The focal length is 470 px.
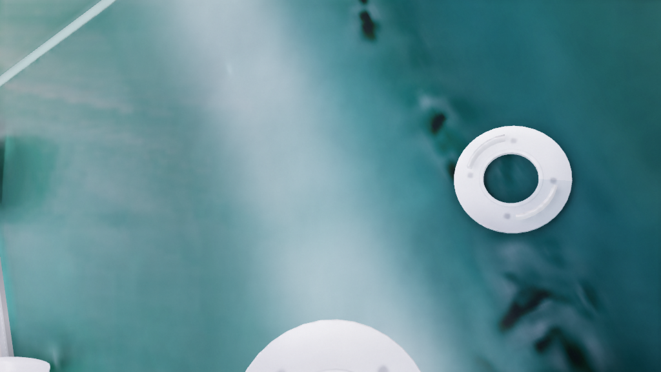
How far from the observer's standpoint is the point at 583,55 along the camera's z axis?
199 millimetres

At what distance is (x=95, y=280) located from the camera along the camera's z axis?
0.267 metres

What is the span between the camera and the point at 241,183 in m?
0.246

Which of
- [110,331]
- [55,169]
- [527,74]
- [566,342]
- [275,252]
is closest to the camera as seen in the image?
[566,342]

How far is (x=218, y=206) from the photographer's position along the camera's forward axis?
248mm

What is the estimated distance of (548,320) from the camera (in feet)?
0.595

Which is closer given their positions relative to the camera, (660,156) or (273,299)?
(660,156)

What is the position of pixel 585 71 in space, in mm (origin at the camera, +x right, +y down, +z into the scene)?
(107, -48, 197)

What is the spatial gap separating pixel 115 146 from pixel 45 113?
7.2 centimetres

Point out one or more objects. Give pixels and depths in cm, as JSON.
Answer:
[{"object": "disc", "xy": [505, 140], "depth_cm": 20.0}]

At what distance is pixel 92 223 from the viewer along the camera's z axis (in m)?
0.278

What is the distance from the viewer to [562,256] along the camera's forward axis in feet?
0.605

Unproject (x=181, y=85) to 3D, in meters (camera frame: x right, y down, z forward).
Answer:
(-0.088, -0.059, 0.277)

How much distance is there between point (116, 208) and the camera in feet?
0.898

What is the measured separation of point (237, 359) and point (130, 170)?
0.422 ft

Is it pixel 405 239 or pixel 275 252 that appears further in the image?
pixel 275 252

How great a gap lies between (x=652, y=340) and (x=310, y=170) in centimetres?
15.5

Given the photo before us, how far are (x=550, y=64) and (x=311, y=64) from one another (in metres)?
0.115
